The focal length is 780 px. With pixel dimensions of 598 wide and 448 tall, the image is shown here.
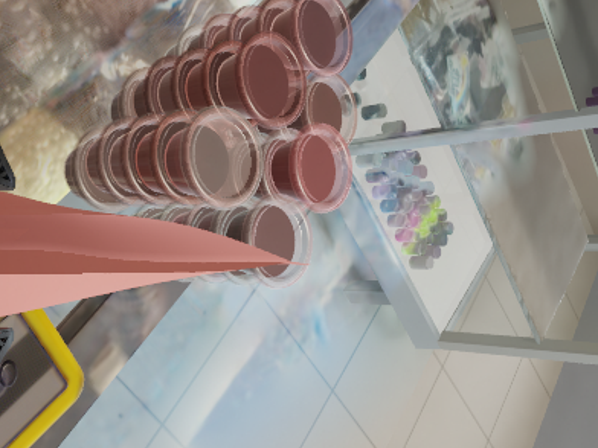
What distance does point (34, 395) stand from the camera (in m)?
0.389

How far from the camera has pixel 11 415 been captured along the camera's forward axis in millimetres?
380

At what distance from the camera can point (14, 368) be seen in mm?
378

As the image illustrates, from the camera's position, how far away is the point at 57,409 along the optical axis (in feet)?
1.316

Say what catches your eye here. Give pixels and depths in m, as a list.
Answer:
- lidded cup [270, 101]: 0.382 m

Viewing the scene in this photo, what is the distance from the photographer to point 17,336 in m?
0.380

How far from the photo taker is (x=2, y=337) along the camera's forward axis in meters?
0.181

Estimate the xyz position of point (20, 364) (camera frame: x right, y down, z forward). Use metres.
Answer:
(-0.138, 0.070, 0.382)

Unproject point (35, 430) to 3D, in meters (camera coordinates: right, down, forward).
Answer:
(-0.134, 0.105, 0.392)

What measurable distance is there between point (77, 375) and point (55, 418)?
0.024 m

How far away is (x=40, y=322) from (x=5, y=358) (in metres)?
0.025

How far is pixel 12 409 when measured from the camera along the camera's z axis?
0.380 meters

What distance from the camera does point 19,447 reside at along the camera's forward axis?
38.5 centimetres

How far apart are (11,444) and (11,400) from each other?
0.023m
